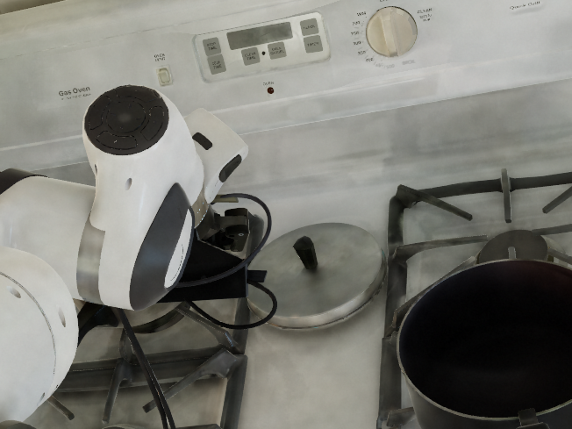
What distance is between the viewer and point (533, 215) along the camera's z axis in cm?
127.9

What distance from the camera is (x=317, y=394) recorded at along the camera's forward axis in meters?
1.133

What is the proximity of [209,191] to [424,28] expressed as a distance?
0.327 m

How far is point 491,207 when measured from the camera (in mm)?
1293

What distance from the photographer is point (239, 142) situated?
3.528 feet

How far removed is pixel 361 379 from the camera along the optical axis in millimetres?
1135

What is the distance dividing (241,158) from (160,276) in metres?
0.190

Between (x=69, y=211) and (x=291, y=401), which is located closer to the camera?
(x=69, y=211)

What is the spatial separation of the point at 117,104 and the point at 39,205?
10.4cm

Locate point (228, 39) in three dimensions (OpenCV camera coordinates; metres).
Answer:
(-0.063, -0.190, 1.267)

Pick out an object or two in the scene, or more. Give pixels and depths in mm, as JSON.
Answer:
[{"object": "black pot", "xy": [537, 377], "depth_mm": 1046}]

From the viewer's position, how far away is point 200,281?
1.041 meters

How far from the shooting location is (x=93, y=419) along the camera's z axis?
47.35 inches

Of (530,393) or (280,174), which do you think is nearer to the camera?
(530,393)

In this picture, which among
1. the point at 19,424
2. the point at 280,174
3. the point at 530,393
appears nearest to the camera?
the point at 19,424

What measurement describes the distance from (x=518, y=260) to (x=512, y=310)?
0.198ft

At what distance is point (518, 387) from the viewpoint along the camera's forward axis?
1.042 m

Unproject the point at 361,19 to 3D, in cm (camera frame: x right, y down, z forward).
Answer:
(8.0, -20.6, 123.4)
